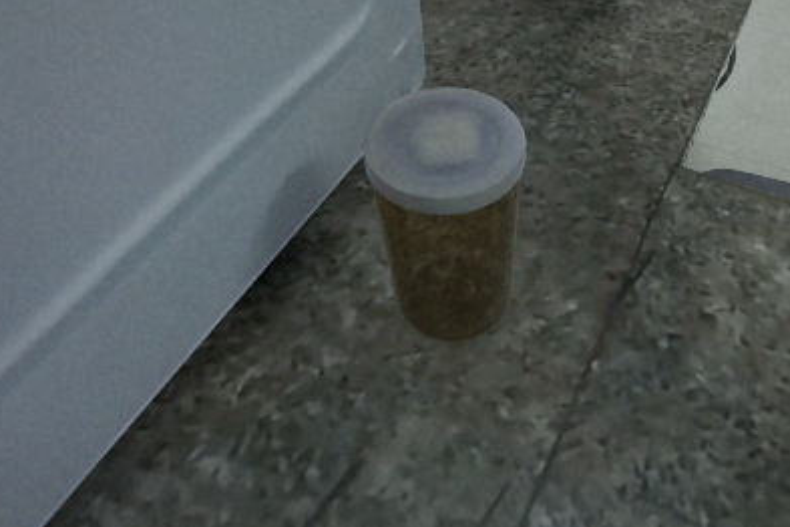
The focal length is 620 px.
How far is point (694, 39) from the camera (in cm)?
50.6
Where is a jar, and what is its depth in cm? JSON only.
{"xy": [459, 284], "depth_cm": 29.2}
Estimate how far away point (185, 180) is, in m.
0.26
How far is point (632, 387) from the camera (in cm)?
32.5
